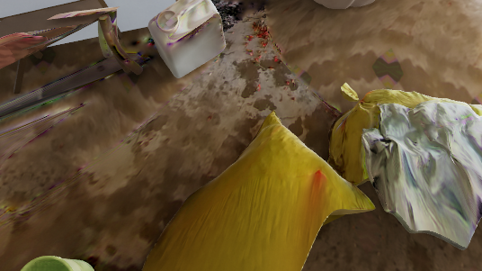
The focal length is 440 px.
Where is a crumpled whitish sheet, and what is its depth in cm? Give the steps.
Position in the image: (432, 181)
Edge pixels: (436, 99), (436, 236)
Size in the image = 236 - 99 = 137 px
Physical size ≈ 63.8 cm
Distance = focal length × physical size / size in the image = 440 × 63.8 / 137 = 204.9 cm
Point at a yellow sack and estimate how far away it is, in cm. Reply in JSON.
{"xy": [351, 146], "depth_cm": 214.8}
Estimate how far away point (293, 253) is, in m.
1.900
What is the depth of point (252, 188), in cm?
201.6
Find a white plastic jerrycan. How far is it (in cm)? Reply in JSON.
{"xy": [186, 35], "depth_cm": 214.1}
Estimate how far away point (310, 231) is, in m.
1.913
